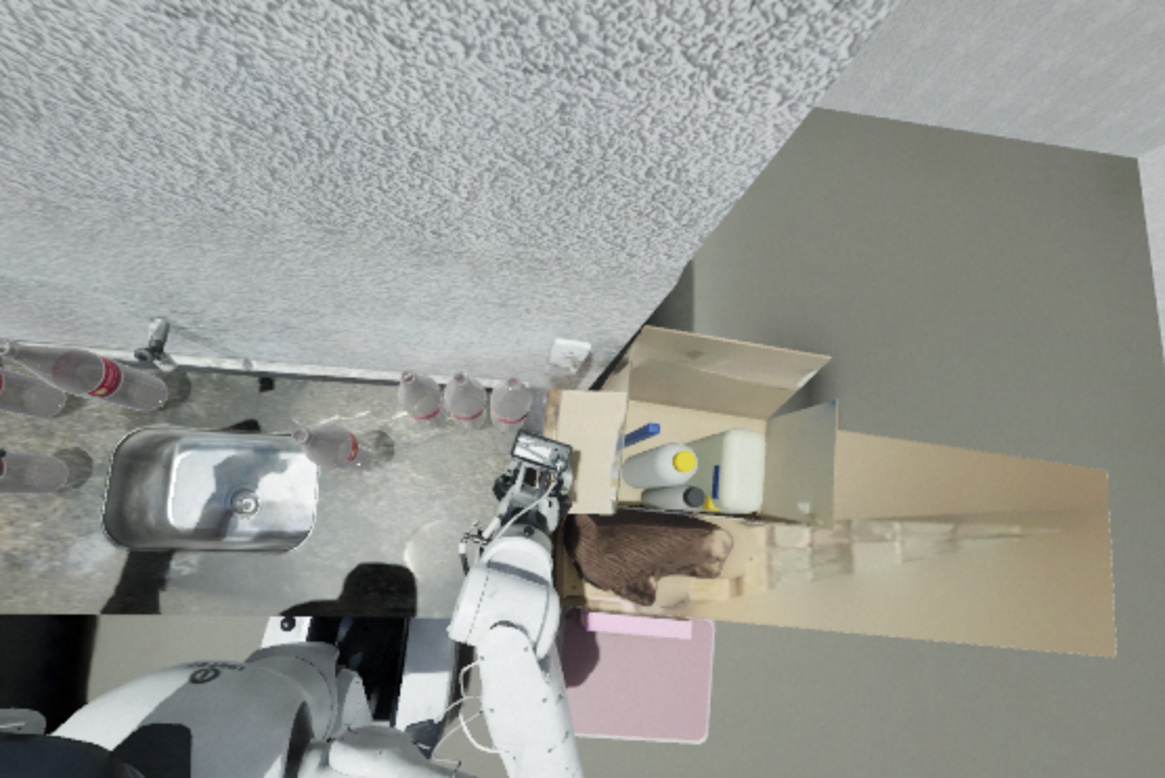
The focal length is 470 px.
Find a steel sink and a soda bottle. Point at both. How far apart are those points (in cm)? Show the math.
Steel sink: at (221, 504), depth ≈ 117.6 cm
Soda bottle: at (321, 447), depth ≈ 82.2 cm
Difference in the image plane ≈ 44.9 cm
Depth difference = 117.6 - 82.2 = 35.4 cm
Straight-line distance = √(difference in the image plane² + depth difference²) = √(44.9² + 35.4²) = 57.2 cm
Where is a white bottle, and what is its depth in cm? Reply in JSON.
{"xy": [652, 470], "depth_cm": 88.6}
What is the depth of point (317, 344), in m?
0.894
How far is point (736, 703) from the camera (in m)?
2.011
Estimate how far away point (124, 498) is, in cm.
105.1
